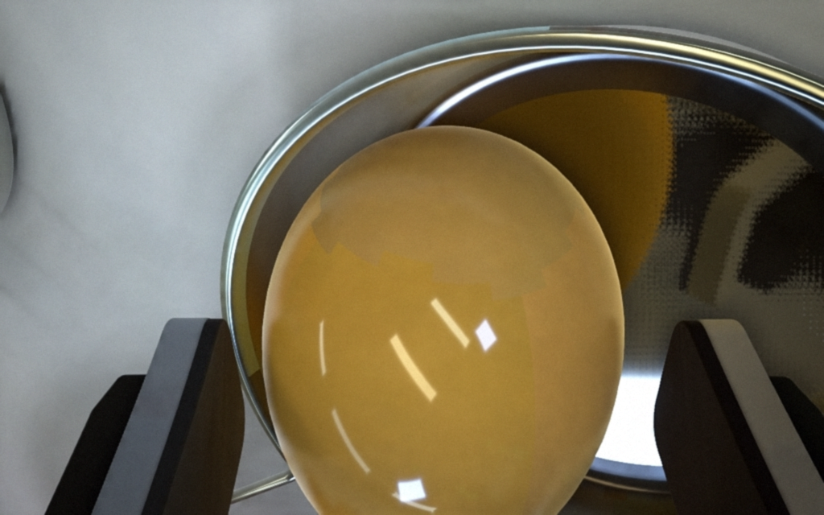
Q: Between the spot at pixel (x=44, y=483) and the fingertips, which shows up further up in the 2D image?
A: the fingertips
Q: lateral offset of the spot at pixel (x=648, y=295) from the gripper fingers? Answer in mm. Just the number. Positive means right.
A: 29
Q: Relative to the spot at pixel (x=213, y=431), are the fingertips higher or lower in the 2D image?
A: higher
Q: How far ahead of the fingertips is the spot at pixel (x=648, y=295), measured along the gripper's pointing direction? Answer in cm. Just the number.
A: 1.1
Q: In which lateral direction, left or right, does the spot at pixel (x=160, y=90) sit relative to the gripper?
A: left
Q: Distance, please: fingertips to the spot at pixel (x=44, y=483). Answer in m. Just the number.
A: 0.180
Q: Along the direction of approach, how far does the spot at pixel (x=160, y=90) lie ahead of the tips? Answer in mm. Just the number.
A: 42
